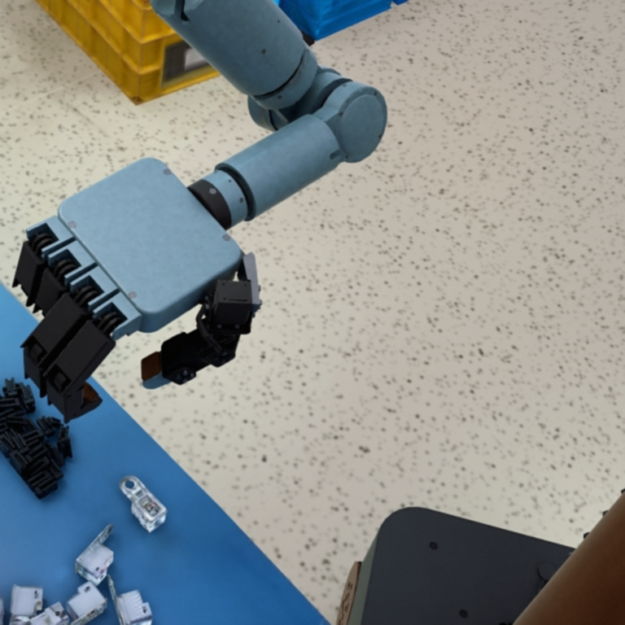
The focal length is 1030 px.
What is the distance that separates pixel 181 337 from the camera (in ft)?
2.496

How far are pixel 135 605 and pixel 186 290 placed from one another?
26.2 cm

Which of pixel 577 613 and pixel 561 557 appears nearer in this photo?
pixel 577 613

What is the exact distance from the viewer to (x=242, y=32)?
72.6 centimetres

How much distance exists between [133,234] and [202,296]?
64 millimetres

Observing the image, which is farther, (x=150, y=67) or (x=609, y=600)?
(x=150, y=67)

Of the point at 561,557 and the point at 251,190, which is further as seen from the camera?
the point at 561,557

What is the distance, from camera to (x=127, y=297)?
2.248ft

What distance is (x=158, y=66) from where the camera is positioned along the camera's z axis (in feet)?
7.844

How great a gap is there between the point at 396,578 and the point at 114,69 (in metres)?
1.496

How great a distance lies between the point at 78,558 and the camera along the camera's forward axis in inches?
31.68

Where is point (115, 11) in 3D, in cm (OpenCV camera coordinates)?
(-44.6, -68.3, 234.3)

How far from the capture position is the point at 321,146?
77.8 centimetres

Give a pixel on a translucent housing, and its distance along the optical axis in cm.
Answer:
[98,568], 80.3 cm

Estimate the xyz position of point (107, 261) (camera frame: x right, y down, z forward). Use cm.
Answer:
(-13.8, -3.4, 69.4)

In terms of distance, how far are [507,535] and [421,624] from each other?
0.682ft

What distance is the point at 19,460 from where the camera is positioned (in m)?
0.853

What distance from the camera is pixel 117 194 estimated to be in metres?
0.721
